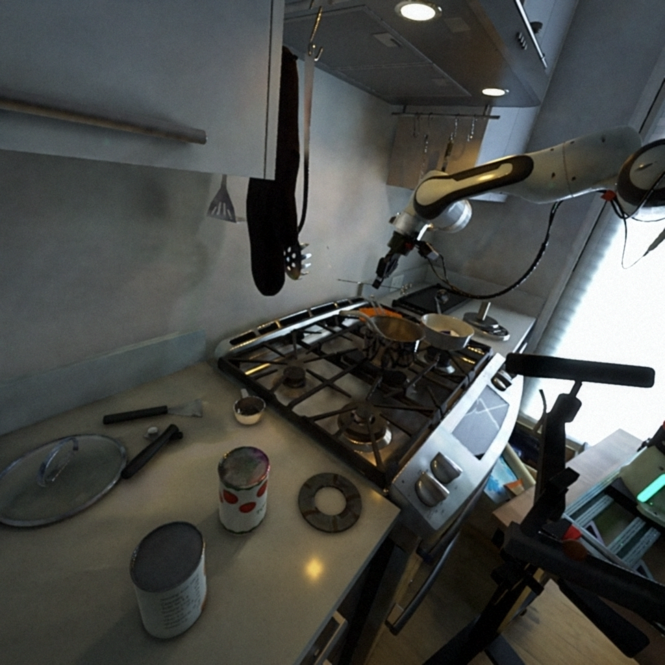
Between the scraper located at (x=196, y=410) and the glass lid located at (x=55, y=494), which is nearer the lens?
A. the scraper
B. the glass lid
B
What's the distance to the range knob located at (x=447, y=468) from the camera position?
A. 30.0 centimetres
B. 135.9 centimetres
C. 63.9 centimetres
C
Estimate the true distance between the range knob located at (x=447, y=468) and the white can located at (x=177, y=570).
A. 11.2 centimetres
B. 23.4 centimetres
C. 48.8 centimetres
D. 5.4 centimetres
C
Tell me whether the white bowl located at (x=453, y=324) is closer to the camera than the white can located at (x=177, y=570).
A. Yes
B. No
B
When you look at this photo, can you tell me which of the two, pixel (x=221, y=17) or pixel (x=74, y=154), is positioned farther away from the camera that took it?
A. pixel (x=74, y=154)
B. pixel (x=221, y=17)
B
